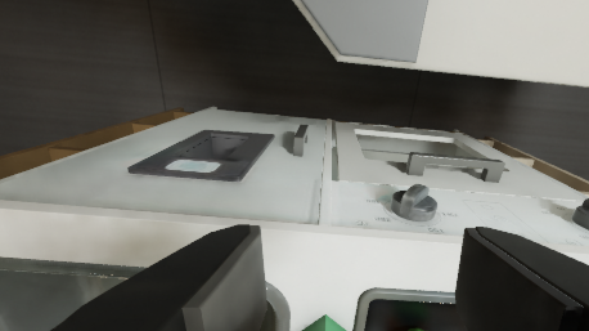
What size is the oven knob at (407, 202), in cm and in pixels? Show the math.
Real size ≈ 4.1 cm
Edge pixels: (391, 202), (437, 202)
Apparent size = 437 - 391 = 46 px
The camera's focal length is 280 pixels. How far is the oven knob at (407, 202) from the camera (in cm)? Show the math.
Distance from the camera = focal length · real size / apparent size = 280 · 4.1 / 46 = 25.0 cm
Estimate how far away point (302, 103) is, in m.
0.69
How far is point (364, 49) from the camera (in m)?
0.25
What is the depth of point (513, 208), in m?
0.29
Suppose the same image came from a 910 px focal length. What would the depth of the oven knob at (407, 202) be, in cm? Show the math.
Distance from the camera = focal length · real size / apparent size = 910 · 4.1 / 46 = 81.1 cm
